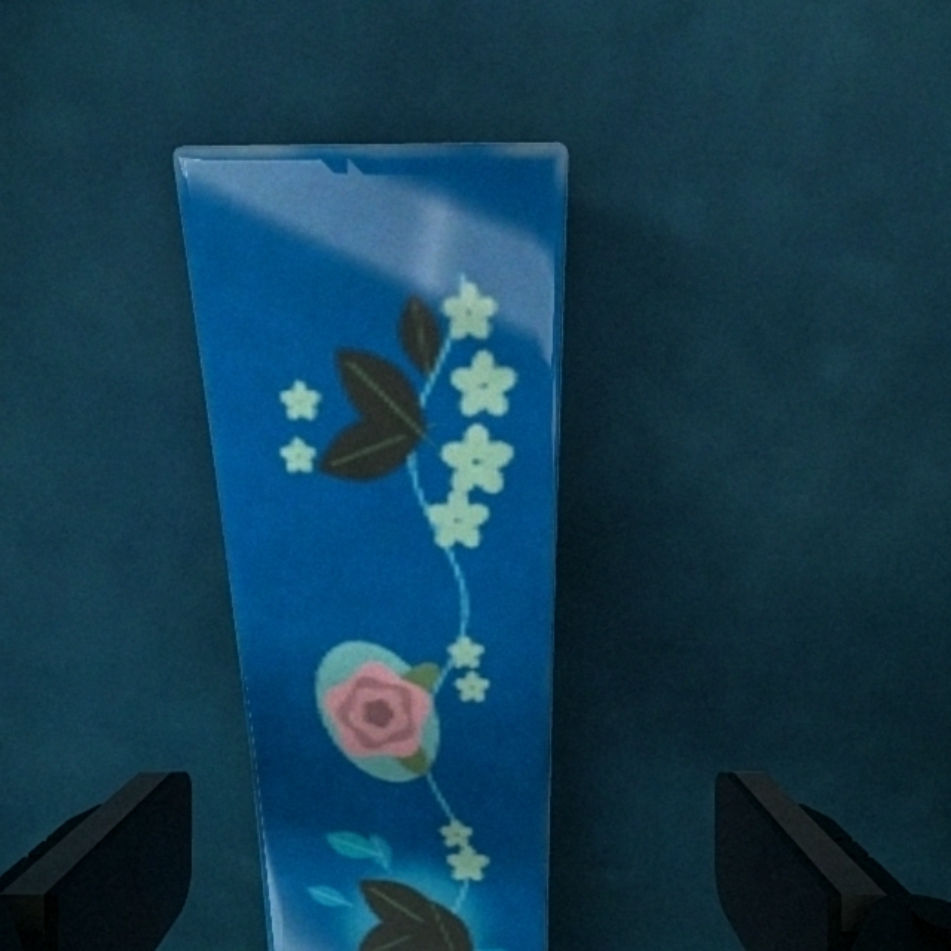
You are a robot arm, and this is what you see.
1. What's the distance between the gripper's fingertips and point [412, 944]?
0.028 m
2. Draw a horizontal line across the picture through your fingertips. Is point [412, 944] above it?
no
